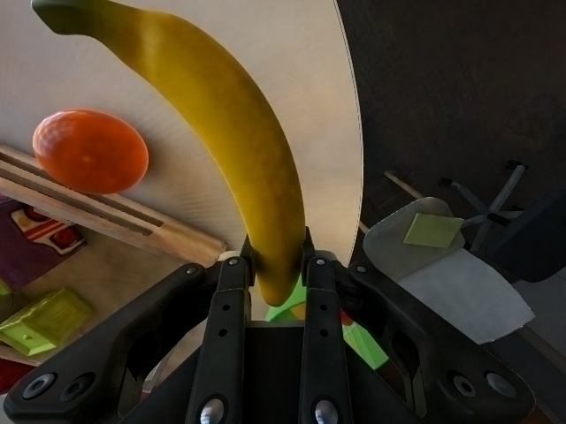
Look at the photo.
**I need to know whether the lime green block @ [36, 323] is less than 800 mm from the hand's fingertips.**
Yes

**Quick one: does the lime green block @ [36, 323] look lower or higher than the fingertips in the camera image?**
Lower

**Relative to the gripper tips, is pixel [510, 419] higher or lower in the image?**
Lower

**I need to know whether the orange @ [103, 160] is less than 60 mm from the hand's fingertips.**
No

